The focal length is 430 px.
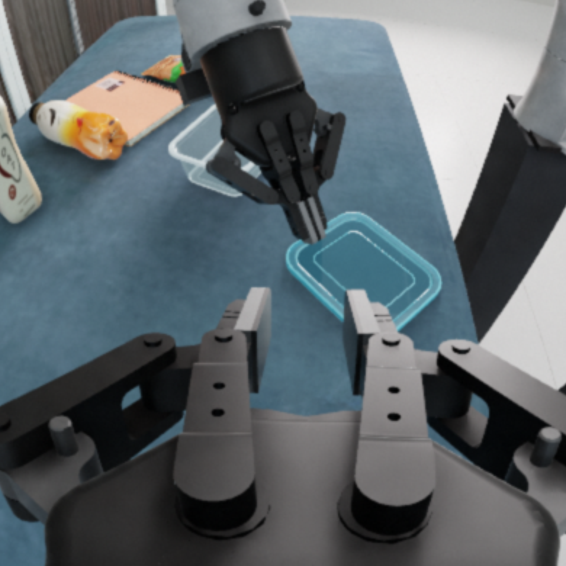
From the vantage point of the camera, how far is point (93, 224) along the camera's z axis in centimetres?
49.3

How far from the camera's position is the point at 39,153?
1.898 feet

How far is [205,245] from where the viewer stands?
0.475 meters

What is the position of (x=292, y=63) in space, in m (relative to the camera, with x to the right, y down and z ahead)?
(0.006, -0.164, 0.292)

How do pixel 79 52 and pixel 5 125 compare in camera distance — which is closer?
pixel 5 125

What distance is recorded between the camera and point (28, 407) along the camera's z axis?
8.0 centimetres

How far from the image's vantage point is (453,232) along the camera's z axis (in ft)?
4.748

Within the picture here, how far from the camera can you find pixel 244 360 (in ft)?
0.348

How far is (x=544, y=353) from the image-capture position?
45.18 inches

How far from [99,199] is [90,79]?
37.8cm

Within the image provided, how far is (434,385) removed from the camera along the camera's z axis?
107 millimetres

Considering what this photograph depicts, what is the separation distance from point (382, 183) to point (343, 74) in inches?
12.28

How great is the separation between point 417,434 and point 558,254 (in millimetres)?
1634

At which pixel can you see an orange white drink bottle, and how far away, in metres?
(84, 125), 0.515 metres

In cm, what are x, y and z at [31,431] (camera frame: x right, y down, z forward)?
(-4.9, 3.2, 7.3)

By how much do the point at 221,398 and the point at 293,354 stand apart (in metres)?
0.319

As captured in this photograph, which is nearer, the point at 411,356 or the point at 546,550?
the point at 546,550

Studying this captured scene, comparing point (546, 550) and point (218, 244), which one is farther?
point (218, 244)
